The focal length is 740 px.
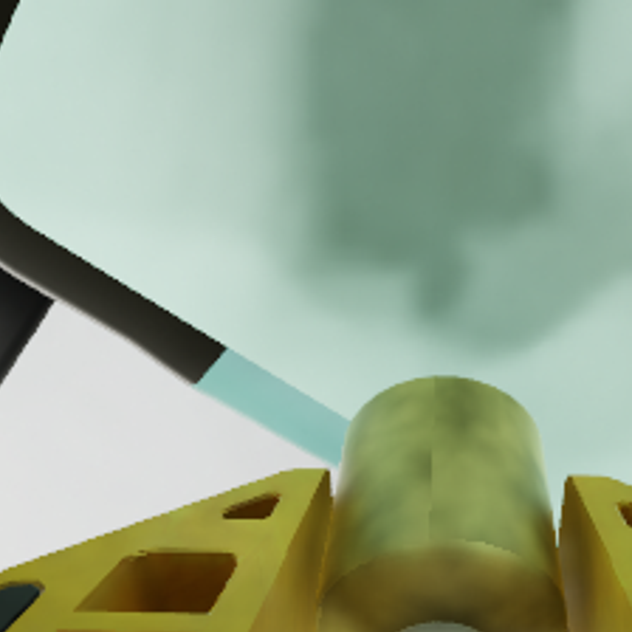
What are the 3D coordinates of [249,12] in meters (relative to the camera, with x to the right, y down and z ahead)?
(-0.008, -0.042, 0.103)

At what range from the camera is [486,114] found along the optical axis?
106 millimetres

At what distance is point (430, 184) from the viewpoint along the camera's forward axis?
4.52 inches

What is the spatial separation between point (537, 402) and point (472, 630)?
67 mm

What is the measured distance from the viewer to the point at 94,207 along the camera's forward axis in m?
0.127

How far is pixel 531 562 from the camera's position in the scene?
0.079 meters

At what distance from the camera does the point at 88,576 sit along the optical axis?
73 millimetres

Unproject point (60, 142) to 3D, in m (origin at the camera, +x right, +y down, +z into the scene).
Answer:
(-0.037, -0.027, 0.120)

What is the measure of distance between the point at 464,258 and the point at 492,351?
0.021 m

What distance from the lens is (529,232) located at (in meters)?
0.117

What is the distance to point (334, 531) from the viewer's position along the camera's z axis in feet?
0.299

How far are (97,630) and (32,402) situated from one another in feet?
0.895

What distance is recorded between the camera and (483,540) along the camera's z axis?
0.259 feet
